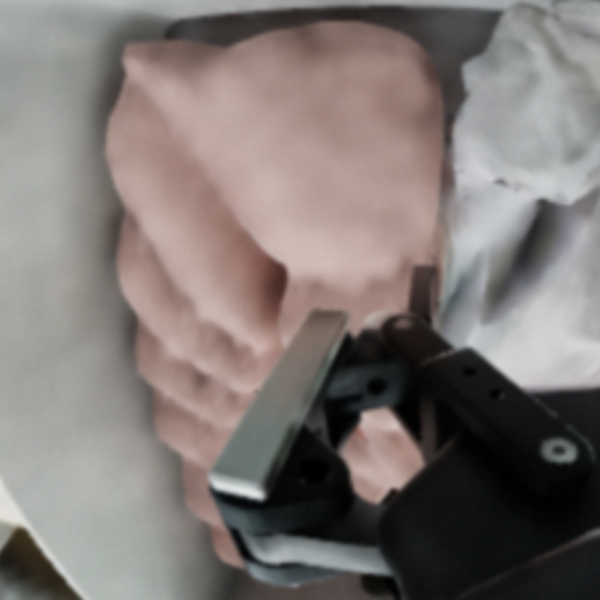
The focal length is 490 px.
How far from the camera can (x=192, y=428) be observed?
9.32 inches

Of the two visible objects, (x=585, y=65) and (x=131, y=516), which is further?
(x=131, y=516)

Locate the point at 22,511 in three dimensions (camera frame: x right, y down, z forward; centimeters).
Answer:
(-11.0, 8.1, 15.7)

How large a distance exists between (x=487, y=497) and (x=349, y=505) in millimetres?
23

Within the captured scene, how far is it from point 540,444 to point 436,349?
0.040 metres

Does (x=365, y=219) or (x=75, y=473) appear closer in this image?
(x=365, y=219)

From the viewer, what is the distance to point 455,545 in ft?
0.209

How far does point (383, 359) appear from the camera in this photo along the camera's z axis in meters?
0.117

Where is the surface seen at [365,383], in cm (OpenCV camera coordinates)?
(1.5, 2.1, 11.9)

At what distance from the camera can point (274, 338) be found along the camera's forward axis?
0.671ft

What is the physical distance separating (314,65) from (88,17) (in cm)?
9.5

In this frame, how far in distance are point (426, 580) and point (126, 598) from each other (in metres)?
0.214

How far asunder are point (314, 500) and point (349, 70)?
0.415 ft

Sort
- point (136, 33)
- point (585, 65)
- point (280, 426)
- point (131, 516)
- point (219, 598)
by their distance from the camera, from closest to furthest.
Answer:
point (280, 426)
point (585, 65)
point (136, 33)
point (131, 516)
point (219, 598)

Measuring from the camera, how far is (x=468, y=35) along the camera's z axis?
0.585ft

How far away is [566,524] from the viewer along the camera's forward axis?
0.061 meters

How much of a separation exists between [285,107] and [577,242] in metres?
0.112

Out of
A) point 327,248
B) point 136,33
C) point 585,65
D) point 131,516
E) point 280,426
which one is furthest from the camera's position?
point 131,516

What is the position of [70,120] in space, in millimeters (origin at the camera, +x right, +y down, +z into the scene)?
(-94, -63, 169)

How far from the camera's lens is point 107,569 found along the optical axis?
0.653ft

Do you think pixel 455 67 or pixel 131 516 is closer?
pixel 455 67

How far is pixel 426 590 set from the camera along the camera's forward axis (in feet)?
0.191

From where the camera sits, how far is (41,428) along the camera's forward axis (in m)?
0.170
